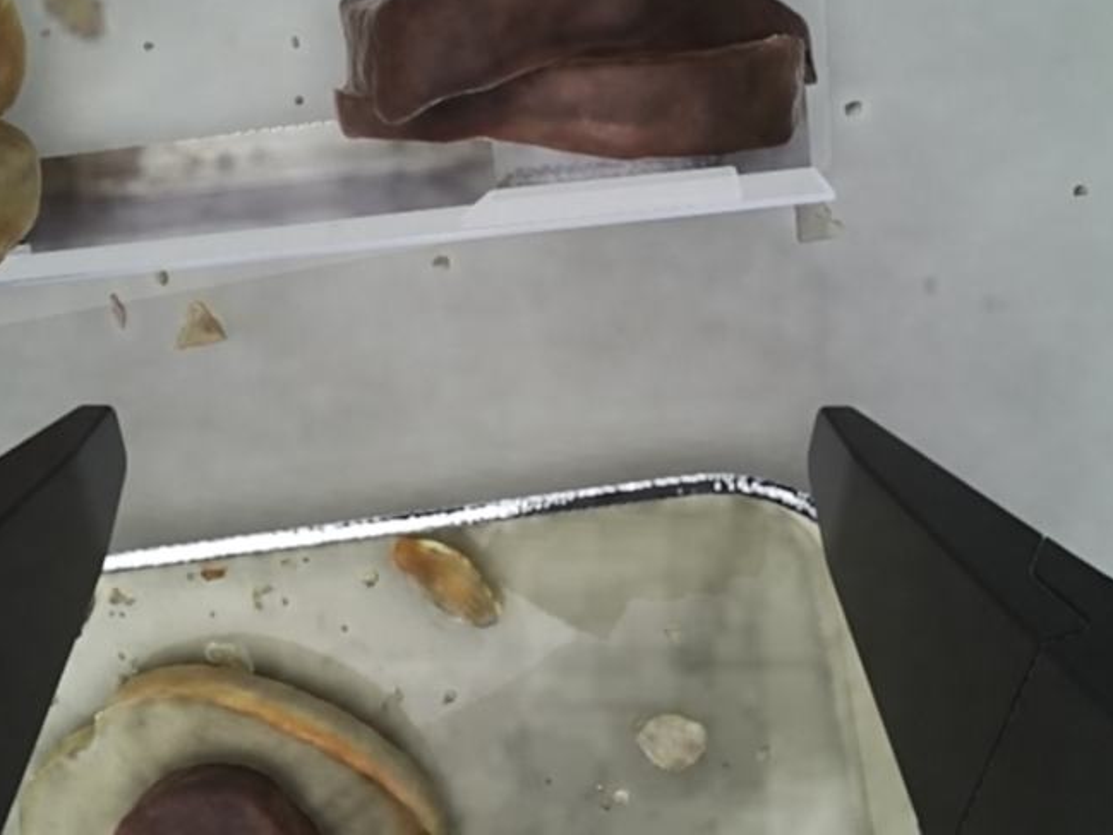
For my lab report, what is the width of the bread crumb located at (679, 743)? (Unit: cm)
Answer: 1.2 cm
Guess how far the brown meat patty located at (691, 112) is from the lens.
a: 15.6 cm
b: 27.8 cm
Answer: a
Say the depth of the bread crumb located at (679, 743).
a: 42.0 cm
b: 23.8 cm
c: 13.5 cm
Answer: b
